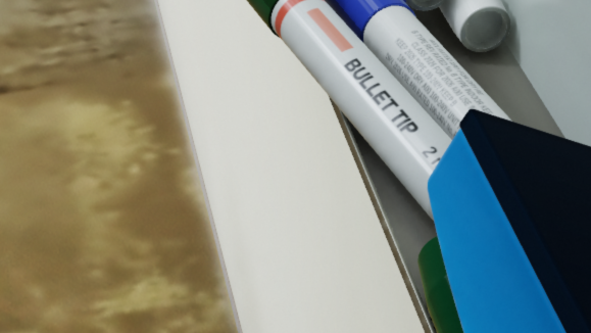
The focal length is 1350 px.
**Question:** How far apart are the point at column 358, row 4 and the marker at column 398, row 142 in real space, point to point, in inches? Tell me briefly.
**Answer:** Best guess: 2.6 inches.

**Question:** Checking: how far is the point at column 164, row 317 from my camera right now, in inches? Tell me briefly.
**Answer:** It's about 58.2 inches away.

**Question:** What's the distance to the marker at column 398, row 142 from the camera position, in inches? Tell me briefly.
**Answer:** It's roughly 13.0 inches from the lens.

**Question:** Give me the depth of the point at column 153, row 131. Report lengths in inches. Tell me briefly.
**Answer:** The depth is 68.8 inches.

